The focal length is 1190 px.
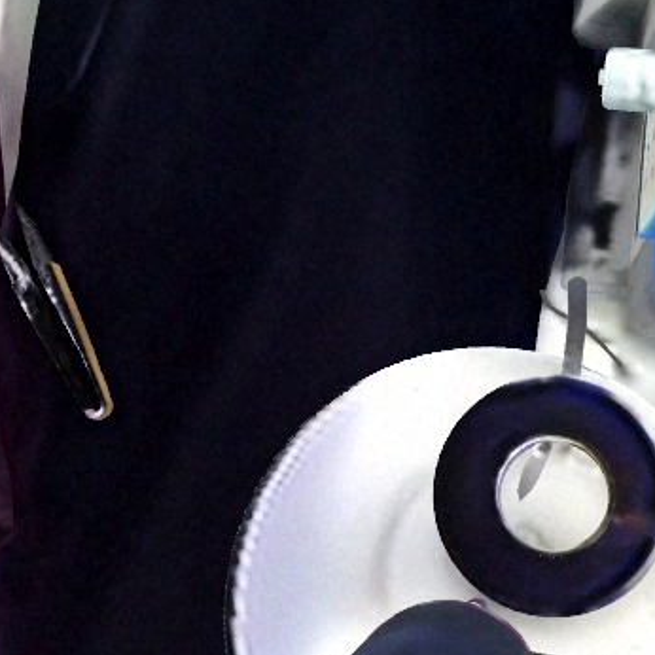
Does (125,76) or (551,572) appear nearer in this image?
(551,572)

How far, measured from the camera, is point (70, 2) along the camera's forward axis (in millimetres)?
582

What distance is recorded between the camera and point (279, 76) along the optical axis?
56.2 cm

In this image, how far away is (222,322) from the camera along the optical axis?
0.55 metres

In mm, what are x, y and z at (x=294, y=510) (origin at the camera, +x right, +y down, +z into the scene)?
(-12, 69, 454)

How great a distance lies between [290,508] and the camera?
454 mm

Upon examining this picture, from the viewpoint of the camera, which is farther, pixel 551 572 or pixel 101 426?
pixel 101 426

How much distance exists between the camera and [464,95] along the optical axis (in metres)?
0.56

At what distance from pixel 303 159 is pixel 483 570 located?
0.22 m

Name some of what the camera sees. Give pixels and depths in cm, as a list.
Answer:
- dark tape roll (523, 591): 41.2 cm
- thread snips (48, 334): 55.4 cm

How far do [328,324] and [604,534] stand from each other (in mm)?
177

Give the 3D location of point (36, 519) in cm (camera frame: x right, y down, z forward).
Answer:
(-12.8, 8.6, 54.6)

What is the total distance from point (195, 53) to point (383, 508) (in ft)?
0.80

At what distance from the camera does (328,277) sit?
542 millimetres

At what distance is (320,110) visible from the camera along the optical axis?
1.812 feet

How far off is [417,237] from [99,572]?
20.4 centimetres

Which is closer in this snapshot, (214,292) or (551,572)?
(551,572)

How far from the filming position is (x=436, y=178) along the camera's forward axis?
550 mm
